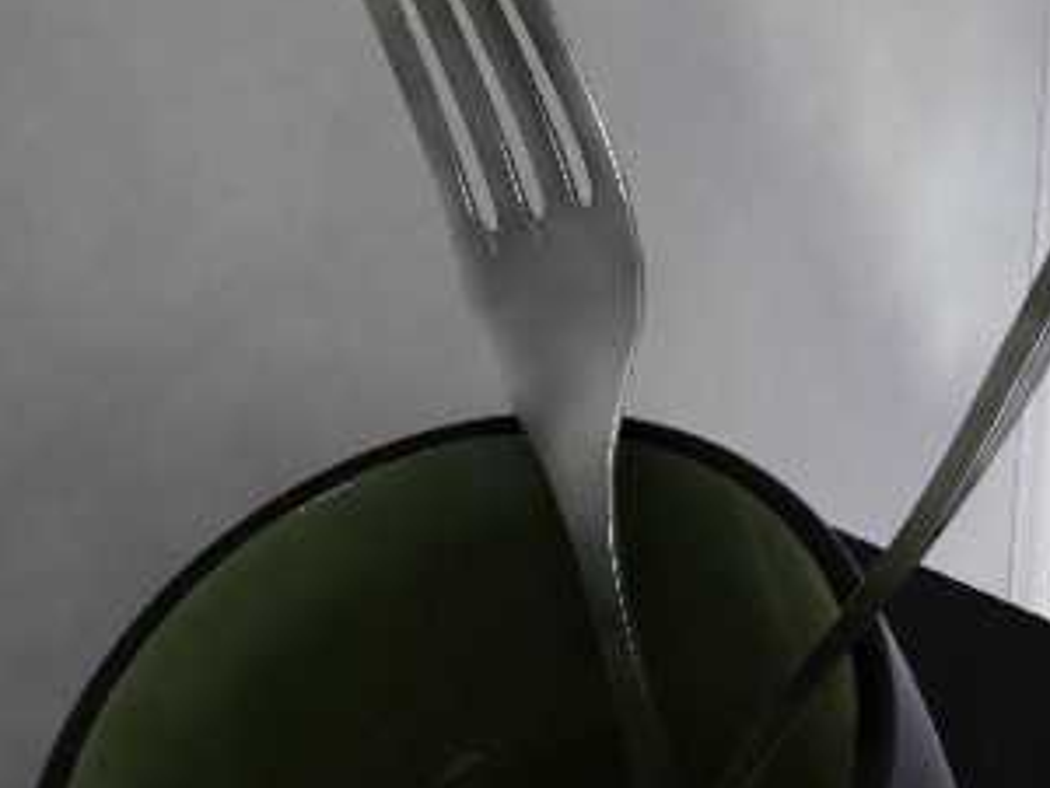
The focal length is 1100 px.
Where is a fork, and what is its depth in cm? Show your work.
Location: (540, 281)
Edge pixels: (483, 356), (647, 300)
Span in the image = sqrt((647 - 483)^2 + (356 - 300)^2) = 173 px
Real span: about 2.2 cm
Depth = focal length * real span / span in the image = 1100 * 2.2 / 173 = 14.0 cm
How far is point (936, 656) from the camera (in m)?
0.233
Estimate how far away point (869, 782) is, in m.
0.094
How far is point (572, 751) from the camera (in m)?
0.195
